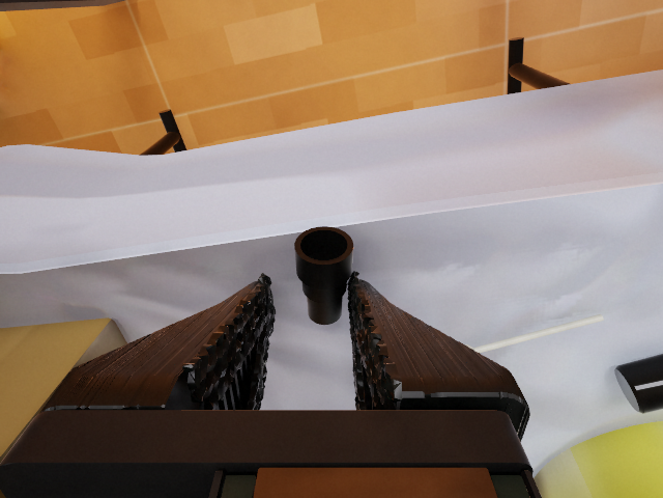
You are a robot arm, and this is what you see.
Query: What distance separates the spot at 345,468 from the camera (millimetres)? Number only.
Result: 51
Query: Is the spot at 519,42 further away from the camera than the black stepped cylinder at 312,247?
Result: yes
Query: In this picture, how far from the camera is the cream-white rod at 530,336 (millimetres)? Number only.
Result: 150
